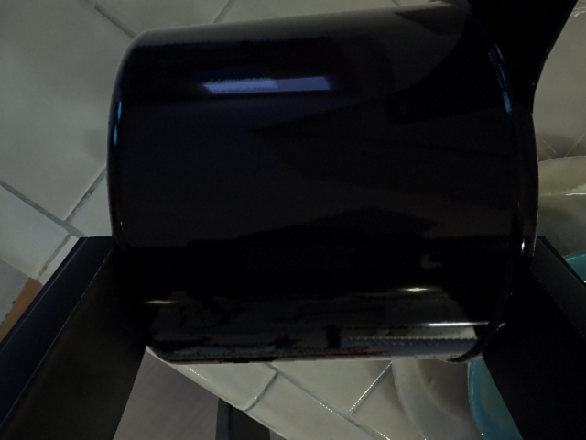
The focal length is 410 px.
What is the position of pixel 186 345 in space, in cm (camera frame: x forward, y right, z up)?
(6.8, -1.8, -2.1)

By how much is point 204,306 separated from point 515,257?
0.046 m

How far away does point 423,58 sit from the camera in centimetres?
6.1

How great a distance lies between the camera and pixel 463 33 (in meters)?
0.063

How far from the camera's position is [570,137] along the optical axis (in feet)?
0.875

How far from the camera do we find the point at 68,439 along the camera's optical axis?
48mm

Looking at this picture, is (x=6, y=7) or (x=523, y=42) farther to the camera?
(x=6, y=7)

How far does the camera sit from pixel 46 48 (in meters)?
0.222

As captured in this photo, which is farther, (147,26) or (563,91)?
(563,91)

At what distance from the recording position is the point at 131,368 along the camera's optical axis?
6.6 cm

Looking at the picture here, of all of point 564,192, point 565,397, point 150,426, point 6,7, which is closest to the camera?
point 565,397

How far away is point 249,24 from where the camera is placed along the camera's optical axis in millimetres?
70

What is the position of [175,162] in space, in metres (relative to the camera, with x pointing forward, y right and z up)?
(0.057, -0.016, 0.008)

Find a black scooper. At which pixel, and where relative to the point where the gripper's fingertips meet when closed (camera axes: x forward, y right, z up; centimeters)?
(394, 188), offset (-1.9, 1.0, 1.2)

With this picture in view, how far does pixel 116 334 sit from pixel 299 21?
0.058m

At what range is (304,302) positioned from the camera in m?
0.062

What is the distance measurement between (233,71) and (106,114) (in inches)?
7.87
